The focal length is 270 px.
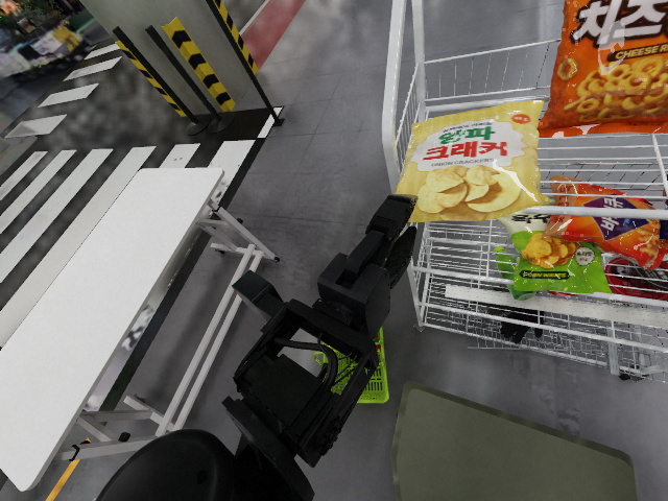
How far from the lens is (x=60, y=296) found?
3.626 ft

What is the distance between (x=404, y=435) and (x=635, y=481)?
1.763 ft

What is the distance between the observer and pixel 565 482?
2.201ft

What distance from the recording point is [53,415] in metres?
0.824

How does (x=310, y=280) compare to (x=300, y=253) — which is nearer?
(x=310, y=280)

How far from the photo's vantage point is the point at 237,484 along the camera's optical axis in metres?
0.157

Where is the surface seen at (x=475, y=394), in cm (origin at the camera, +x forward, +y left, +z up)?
(103.6, -54.9, -55.7)

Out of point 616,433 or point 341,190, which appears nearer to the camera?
point 616,433

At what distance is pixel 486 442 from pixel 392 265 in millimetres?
758

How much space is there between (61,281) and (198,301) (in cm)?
66.2

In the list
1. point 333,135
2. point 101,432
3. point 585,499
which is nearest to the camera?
point 585,499

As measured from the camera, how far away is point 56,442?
2.543 ft

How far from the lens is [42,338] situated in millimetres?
1015

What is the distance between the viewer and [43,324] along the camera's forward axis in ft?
3.462

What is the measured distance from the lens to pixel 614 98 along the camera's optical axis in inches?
14.64

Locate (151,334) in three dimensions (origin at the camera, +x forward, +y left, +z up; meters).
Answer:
(1.697, 1.157, -0.534)

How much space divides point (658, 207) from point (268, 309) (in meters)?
1.703
